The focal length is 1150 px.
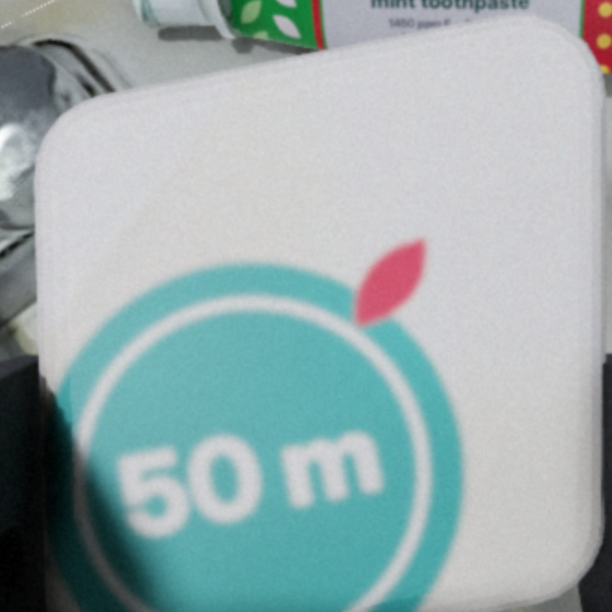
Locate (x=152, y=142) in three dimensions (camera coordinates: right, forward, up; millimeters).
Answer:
(-11, 80, 11)

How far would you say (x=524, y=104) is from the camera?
80 mm

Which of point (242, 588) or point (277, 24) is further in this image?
point (277, 24)

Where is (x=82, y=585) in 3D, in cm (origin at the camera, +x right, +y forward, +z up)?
(-1.5, 7.8, -1.9)

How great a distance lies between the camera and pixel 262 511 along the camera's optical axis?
0.256ft

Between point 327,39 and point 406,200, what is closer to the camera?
point 406,200

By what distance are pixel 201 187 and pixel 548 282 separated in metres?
0.025

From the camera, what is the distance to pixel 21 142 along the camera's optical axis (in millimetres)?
280

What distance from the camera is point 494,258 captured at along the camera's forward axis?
79mm

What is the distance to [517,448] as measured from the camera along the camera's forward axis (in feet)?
0.257

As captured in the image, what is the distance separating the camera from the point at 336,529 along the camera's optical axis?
7.8 centimetres

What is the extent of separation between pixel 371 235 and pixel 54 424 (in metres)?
0.025

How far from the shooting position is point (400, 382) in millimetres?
79

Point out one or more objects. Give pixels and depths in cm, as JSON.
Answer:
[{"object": "white dental floss pack", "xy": [319, 240], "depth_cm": 8.0}]

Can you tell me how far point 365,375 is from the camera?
0.079m

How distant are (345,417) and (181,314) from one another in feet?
0.044

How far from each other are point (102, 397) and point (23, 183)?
8.53 inches
